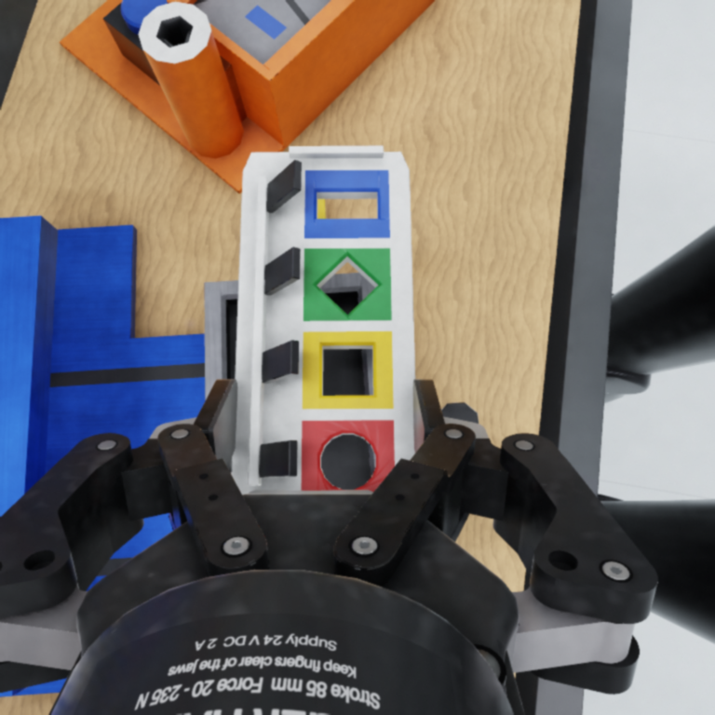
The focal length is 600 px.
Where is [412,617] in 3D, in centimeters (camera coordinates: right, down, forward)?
(0.8, 3.6, 8.3)

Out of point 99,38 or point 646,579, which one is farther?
point 99,38

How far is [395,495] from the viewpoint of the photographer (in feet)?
0.437

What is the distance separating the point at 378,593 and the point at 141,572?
6.0 centimetres

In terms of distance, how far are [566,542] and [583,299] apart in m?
0.269

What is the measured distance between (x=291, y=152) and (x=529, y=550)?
16.2cm

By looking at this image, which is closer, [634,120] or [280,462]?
[280,462]

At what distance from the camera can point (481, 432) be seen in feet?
0.586

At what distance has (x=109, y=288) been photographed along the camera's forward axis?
0.340 m

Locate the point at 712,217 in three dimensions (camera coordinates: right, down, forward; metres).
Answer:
(0.786, -0.310, 1.318)

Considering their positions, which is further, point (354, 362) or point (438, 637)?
point (354, 362)

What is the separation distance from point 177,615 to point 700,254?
0.511 meters

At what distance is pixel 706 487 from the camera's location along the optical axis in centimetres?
118.6

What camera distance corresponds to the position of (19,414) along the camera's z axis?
0.206 metres

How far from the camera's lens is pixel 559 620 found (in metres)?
0.116

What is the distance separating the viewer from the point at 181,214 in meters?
0.358

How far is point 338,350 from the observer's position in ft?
0.976
